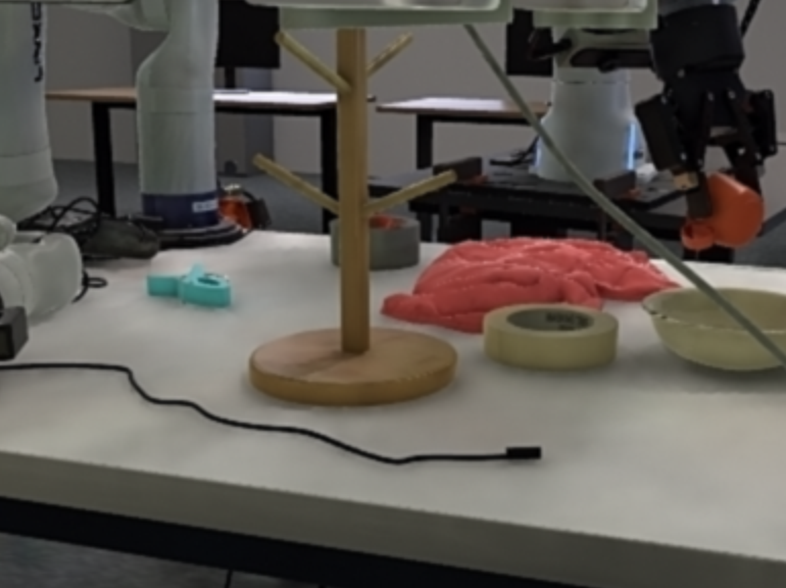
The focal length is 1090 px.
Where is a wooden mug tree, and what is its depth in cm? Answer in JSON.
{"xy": [429, 368], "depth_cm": 81.4}
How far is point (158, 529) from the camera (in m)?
0.797
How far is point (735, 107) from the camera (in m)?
0.911
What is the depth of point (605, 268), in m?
1.143
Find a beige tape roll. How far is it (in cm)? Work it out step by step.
Pixel: (542, 350)
Opposite edges: (484, 337), (618, 337)
Size in pixels = 618 - 484 = 134 px
Physical size ≈ 11.1 cm
Depth = focal length × physical size / size in pixels = 1090 × 11.1 / 134 = 90.3 cm
